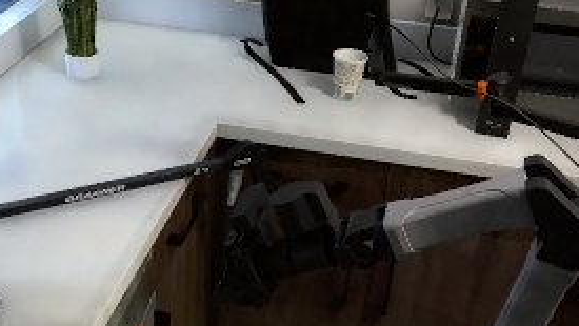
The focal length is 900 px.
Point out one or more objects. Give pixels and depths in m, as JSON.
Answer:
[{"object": "small green plant", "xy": [78, 70], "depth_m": 2.303}]

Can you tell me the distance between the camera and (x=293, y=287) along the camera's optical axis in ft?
7.78

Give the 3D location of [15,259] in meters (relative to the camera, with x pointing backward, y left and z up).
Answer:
(-1.596, 0.494, -0.175)

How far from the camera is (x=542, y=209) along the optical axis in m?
1.06

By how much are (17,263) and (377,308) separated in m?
1.07

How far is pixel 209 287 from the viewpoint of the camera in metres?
2.41

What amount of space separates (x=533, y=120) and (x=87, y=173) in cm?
91.1

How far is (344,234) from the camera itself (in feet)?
3.91

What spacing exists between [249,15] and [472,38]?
0.73 meters

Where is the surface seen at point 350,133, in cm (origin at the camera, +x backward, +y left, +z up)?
(-216.1, -14.5, 6.9)

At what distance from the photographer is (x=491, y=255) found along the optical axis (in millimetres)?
2210

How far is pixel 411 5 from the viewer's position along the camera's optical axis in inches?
101.55

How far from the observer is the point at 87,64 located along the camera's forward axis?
230.0 centimetres

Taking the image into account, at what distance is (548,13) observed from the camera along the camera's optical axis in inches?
84.64
